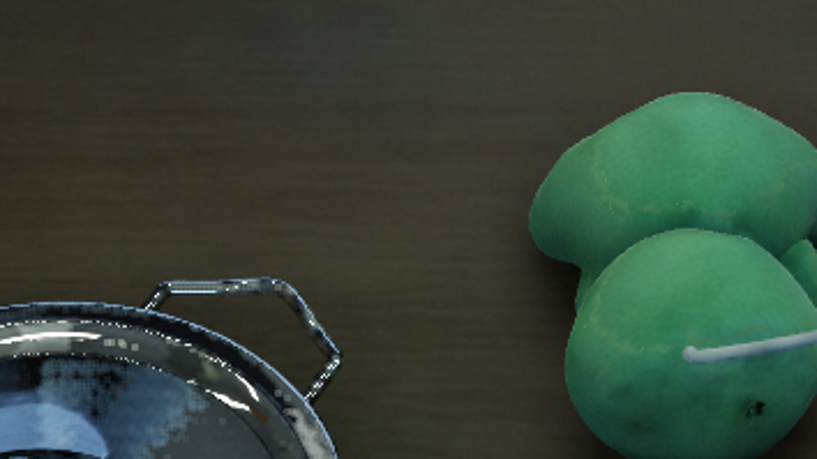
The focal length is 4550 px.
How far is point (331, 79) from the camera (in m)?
0.80
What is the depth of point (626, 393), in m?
0.71
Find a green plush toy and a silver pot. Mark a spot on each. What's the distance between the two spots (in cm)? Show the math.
Green plush toy: at (739, 215), depth ≈ 72.3 cm
Silver pot: at (324, 377), depth ≈ 70.7 cm
Offset in the image plane ≈ 7.0 cm
Depth offset = 72.3 - 70.7 = 1.6 cm
Distance = √(offset in the image plane² + depth offset²) = √(7.0² + 1.6²) = 7.2 cm
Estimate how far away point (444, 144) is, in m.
0.78
